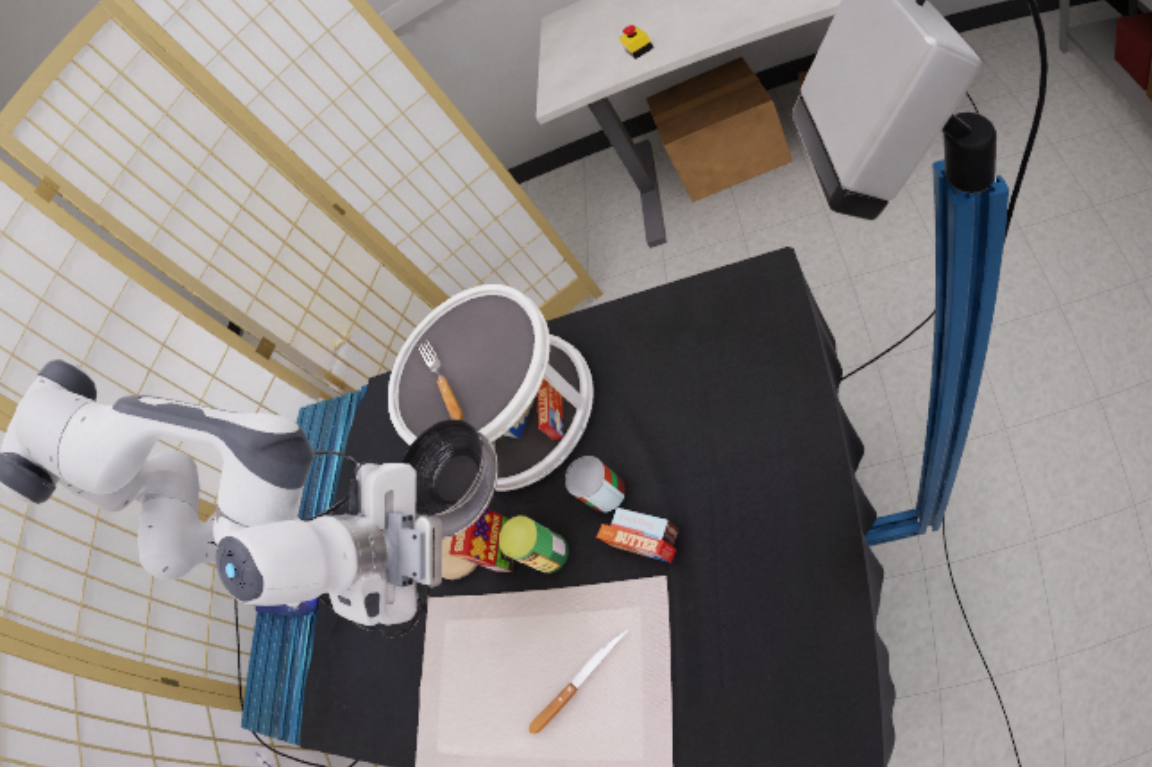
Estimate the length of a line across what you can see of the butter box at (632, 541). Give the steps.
Physical size ≈ 11.1 cm
Edge pixels: (599, 532), (674, 553)
Size in the image = √((674 - 599)² + (553 - 532)²) = 78 px
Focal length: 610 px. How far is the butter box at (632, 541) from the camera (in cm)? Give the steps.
Depth = focal length · physical size / size in the image = 610 · 11.1 / 78 = 86.8 cm
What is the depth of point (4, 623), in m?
0.768
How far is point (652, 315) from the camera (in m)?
1.067
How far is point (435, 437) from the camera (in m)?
0.851
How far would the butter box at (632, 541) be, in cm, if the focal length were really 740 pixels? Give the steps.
Depth = focal length · physical size / size in the image = 740 · 11.1 / 78 = 105.3 cm
